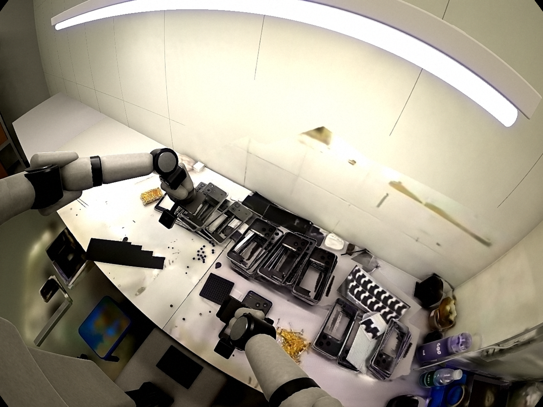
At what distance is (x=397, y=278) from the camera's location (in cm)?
75.7

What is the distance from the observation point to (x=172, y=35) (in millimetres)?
596

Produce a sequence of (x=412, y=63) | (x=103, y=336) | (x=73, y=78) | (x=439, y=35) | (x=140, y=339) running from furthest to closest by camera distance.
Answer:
(x=73, y=78)
(x=140, y=339)
(x=103, y=336)
(x=412, y=63)
(x=439, y=35)

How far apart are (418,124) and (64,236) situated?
4.748ft

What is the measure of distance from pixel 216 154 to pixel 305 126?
1.343 ft

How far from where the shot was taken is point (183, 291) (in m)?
0.62

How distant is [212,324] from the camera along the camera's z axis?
57.3 centimetres

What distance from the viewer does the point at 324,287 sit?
609mm

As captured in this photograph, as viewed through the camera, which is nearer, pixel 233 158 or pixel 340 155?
pixel 340 155

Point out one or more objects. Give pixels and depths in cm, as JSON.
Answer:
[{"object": "clear water bottle", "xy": [446, 373], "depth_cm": 40.5}, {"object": "black stepped sheet", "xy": [117, 253], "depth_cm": 64.2}]

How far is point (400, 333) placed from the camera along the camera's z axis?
1.991 feet

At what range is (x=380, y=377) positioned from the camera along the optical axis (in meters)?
0.51

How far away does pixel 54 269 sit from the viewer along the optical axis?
1.12 metres

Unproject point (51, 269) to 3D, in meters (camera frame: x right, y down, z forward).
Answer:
(-1.667, 0.498, 1.118)

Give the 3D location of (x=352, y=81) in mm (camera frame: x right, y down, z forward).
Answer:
(196, -294, 476)

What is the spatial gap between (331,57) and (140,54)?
78.7cm

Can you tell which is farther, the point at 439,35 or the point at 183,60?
the point at 183,60

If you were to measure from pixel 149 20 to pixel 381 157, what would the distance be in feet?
3.10
